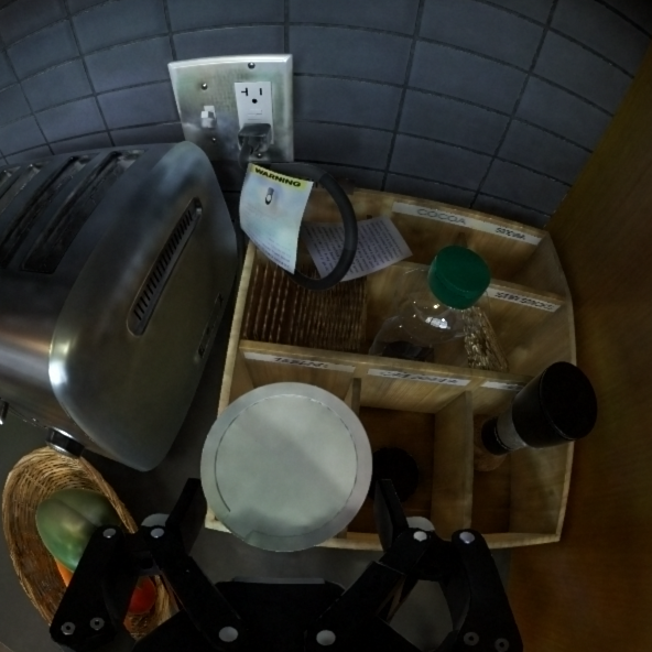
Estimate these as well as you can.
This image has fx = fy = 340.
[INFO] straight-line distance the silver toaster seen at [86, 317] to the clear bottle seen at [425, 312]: 21 cm
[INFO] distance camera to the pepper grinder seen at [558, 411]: 19 cm
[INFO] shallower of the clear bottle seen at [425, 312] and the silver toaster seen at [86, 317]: the silver toaster
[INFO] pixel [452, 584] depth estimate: 10 cm
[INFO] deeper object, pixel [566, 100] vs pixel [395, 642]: pixel [566, 100]
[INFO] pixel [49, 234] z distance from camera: 18 cm
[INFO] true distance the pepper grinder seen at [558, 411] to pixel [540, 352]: 13 cm
